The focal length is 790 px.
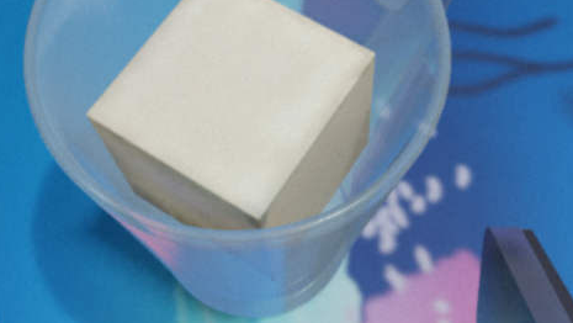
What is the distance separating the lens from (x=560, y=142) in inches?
11.88

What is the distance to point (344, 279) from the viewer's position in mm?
281

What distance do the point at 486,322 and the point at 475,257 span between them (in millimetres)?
156

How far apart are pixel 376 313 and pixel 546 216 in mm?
74

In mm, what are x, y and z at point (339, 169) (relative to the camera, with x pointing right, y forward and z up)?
(15, 220, -2)

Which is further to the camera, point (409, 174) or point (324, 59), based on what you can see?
point (409, 174)

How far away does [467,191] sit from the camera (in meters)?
0.294

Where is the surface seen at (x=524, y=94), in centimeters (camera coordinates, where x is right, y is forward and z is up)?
(9.3, 31.0, 2.6)

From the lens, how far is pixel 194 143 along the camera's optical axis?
7.24 inches

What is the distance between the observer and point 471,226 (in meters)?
0.289

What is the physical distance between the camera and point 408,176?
296mm

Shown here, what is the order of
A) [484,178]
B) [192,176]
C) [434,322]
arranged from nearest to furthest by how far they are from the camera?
[192,176]
[434,322]
[484,178]

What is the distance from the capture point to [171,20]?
0.198 meters

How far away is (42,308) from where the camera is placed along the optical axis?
27.6cm

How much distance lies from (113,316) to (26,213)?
51mm

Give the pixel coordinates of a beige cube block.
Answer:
(231, 53)

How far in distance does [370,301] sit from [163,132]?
122 mm
